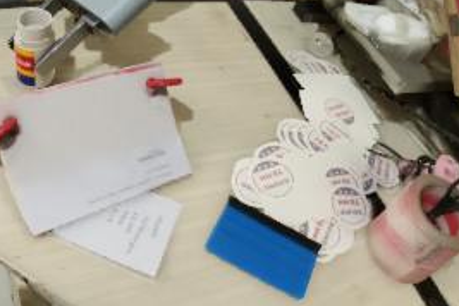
Prompt: How long is it, the blue squeegee at (248, 244) in cm? Answer in a sentence.
Response: At its longest, the blue squeegee at (248, 244) measures roughly 13.0 centimeters.

Prompt: distance camera the blue squeegee at (248, 244)
In cm, please. Answer in a sentence.
Response: The camera is separated from the blue squeegee at (248, 244) by 49.5 centimeters.

